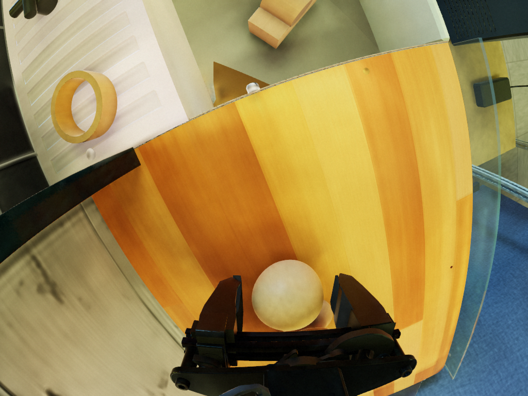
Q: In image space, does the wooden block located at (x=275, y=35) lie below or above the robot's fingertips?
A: above
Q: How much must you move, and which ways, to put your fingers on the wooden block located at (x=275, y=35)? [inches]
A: left 0.2 in / up 6.6 in / forward 2.4 in
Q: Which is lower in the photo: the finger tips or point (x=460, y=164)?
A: the finger tips
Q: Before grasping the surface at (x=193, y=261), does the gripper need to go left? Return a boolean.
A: true
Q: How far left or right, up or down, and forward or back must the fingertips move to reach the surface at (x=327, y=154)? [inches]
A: right 0.8 in / up 3.1 in / forward 0.3 in
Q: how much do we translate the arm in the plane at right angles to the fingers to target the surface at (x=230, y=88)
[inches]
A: left 1.7 in / up 5.2 in
